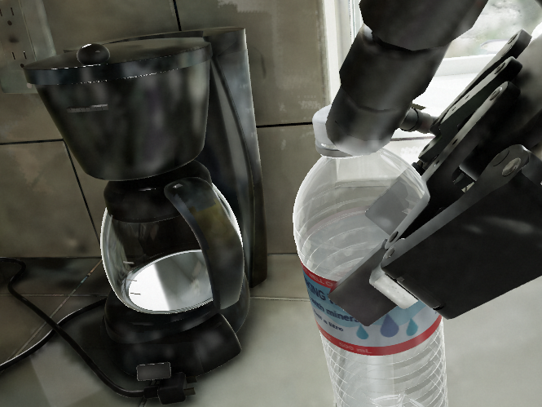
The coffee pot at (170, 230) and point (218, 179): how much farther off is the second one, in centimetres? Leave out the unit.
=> 13.0
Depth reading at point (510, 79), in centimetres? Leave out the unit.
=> 17.0
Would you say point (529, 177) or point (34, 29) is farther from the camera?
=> point (34, 29)
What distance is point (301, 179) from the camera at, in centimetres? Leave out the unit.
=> 50.5
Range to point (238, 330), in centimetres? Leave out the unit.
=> 44.1
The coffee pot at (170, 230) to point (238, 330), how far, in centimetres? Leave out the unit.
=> 12.5
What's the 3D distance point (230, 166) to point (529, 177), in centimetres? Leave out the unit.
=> 39.3
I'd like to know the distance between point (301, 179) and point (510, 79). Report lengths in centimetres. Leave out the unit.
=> 34.0
